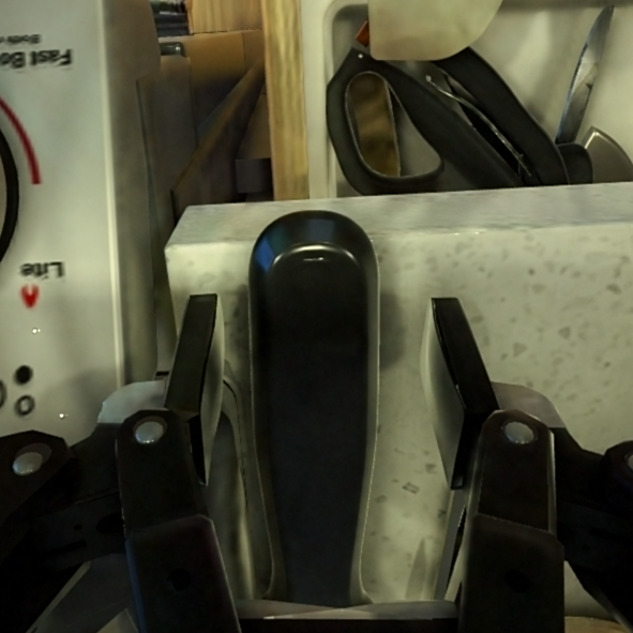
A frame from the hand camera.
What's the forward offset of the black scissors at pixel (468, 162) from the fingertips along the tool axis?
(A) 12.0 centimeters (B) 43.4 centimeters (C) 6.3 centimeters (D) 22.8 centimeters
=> (A) 12.0 centimeters
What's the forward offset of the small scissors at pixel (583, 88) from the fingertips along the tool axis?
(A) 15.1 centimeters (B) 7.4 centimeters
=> (A) 15.1 centimeters
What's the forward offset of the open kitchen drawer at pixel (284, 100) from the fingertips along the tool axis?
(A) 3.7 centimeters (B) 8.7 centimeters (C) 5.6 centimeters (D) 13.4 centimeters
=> (B) 8.7 centimeters
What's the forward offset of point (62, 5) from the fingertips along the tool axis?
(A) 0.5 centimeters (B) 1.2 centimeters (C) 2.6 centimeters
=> (C) 2.6 centimeters
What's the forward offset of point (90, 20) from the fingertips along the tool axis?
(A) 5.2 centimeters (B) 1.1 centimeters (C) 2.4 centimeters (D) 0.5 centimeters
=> (C) 2.4 centimeters
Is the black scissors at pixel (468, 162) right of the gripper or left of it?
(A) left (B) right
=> (B) right
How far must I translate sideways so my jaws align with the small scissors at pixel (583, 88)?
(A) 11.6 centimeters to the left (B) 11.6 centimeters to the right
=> (B) 11.6 centimeters to the right
